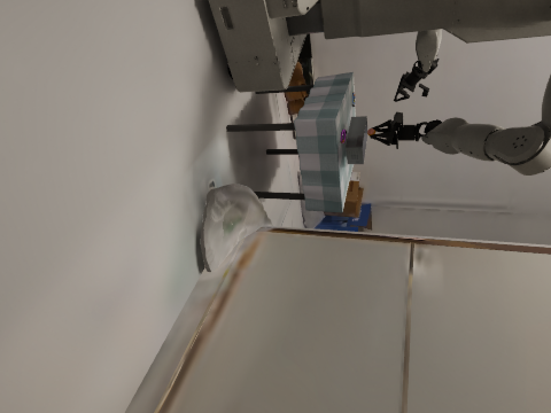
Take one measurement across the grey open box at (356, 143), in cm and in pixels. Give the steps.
Physical size ≈ 20.6 cm
Edges: (356, 117), (356, 164)
Size in the image = 164 - 117 = 47 px
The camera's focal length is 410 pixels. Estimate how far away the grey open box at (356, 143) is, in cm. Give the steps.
Depth = focal length * physical size / size in the image = 410 * 20.6 / 47 = 179.7 cm
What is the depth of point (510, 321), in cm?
112.1
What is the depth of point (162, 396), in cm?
114.6
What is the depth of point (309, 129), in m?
1.495
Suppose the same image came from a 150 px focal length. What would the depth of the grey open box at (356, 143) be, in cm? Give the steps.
Depth = focal length * physical size / size in the image = 150 * 20.6 / 47 = 65.7 cm
